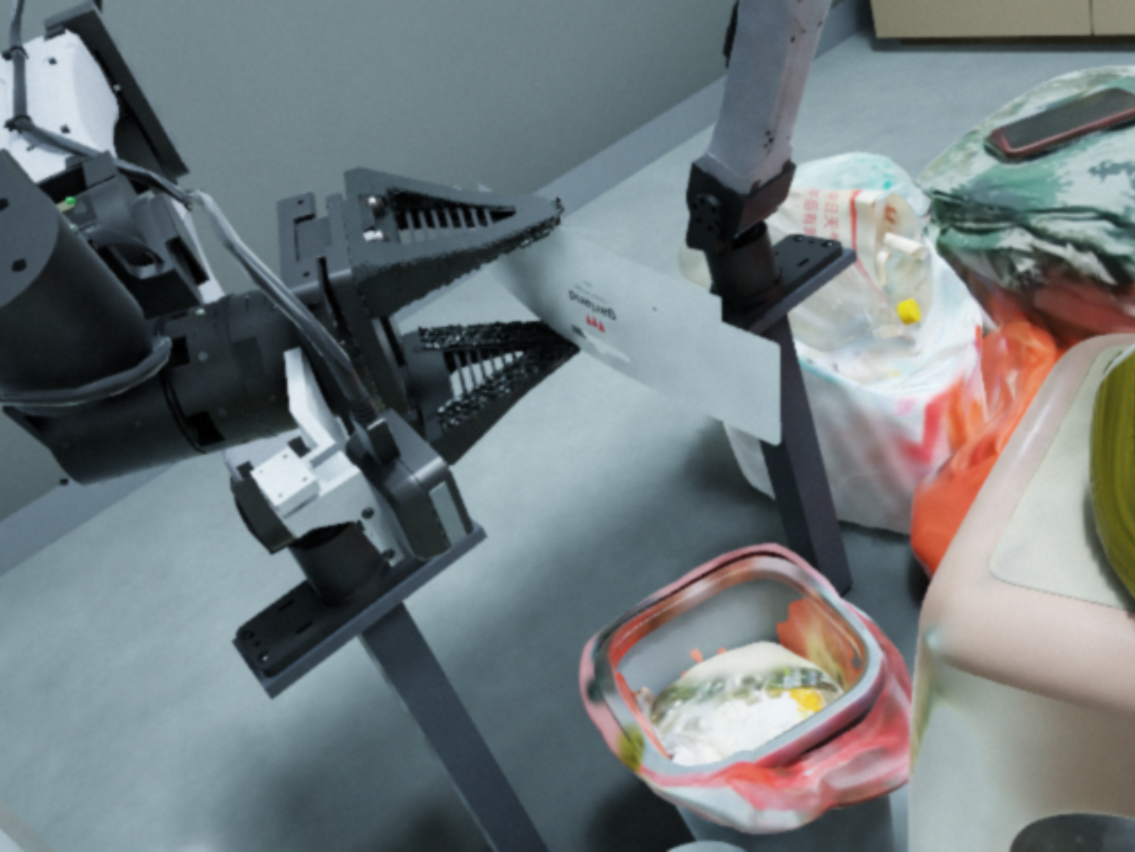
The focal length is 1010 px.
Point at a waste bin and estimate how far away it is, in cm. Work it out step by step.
Position in the image: (641, 654)
Edges: (652, 594), (895, 843)
Span in pixels = √((895 − 652)² + (843 − 594)²) = 348 px
Physical span ≈ 29.9 cm
Depth = focal length × physical span / span in pixels = 1010 × 29.9 / 348 = 86.8 cm
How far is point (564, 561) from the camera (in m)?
1.39
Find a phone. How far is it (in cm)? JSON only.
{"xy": [1073, 118], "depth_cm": 116.3}
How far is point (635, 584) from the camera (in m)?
1.31
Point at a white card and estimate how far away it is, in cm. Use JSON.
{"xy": [554, 288], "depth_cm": 39.9}
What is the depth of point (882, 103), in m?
2.28
